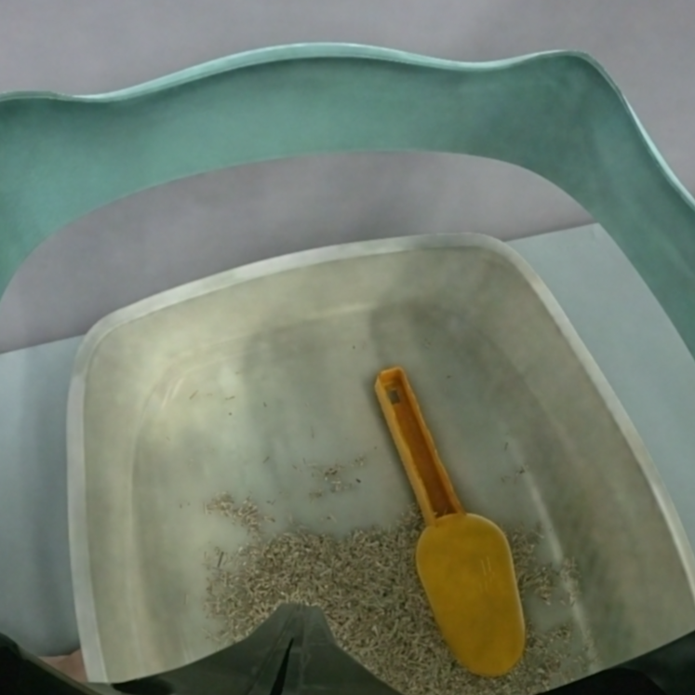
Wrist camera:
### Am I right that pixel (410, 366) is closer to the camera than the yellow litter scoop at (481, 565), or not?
no

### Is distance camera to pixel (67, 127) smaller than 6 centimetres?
no

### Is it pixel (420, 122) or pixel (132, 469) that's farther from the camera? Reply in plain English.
That would be pixel (132, 469).

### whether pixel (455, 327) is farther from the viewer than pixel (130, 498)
yes

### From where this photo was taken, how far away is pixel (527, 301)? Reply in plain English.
Estimated at 28.6 centimetres.

